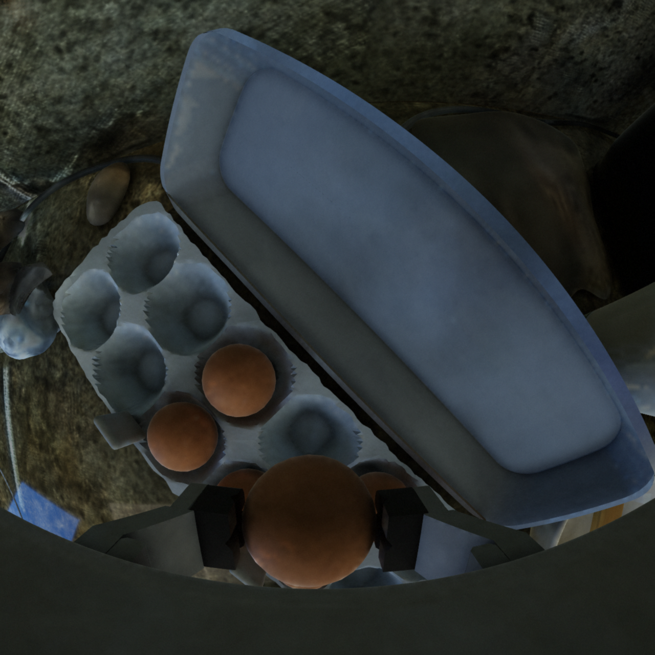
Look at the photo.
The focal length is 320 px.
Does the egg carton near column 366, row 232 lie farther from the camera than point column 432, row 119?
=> No
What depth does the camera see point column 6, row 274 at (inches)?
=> About 4 in
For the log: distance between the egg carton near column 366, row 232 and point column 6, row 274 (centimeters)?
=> About 19 cm
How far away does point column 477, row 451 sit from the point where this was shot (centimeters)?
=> About 16 cm
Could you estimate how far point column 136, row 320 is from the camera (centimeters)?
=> About 16 cm
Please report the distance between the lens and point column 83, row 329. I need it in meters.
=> About 0.17 m
